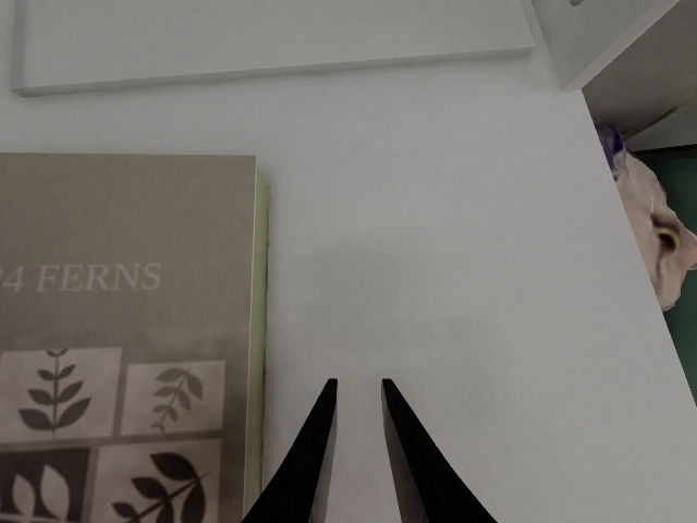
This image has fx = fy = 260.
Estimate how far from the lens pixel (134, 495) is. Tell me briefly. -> Along the camera's viewing axis, pixel (134, 495) is 11.5 cm out.
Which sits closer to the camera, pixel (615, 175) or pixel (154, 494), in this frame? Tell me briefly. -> Of pixel (615, 175) and pixel (154, 494), the shallower in depth is pixel (154, 494).
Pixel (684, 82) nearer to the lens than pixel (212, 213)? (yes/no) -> no
